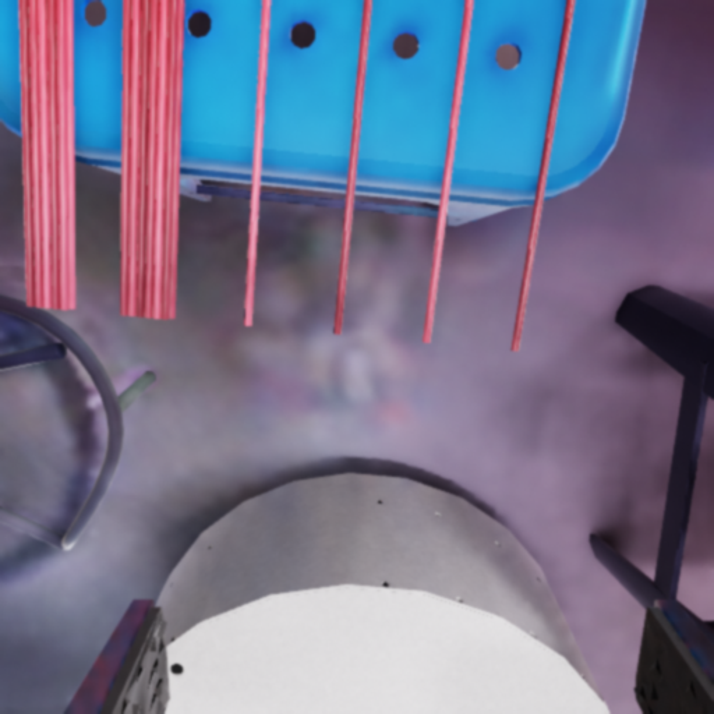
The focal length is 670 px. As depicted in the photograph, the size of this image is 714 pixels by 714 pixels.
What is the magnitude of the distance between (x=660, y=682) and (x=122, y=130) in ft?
0.862

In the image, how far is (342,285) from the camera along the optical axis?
29.2 centimetres

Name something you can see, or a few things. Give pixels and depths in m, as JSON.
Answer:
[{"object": "single red wire", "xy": [550, 130], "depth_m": 0.276}, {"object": "dark curved wire", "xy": [91, 361], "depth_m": 0.635}, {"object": "blue plastic stool", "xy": [488, 170], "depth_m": 0.283}]

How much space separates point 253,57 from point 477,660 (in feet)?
1.644

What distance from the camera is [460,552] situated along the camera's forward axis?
63.8cm

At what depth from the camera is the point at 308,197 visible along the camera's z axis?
22.14 inches

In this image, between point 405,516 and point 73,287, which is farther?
point 405,516

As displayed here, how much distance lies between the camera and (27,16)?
0.863 feet

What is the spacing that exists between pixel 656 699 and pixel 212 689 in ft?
1.738

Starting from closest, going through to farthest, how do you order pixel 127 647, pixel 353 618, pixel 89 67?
pixel 127 647, pixel 89 67, pixel 353 618

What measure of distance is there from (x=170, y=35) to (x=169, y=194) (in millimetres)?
61

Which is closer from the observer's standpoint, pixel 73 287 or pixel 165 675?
pixel 165 675

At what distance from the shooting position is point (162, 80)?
0.268 m

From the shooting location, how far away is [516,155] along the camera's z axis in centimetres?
28.1

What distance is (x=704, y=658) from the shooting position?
11.7 cm

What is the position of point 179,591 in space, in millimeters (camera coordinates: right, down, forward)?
(-175, 231, 659)

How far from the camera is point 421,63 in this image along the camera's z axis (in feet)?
0.893

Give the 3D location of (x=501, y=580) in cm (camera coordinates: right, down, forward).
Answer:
(13.5, 20.9, 62.6)
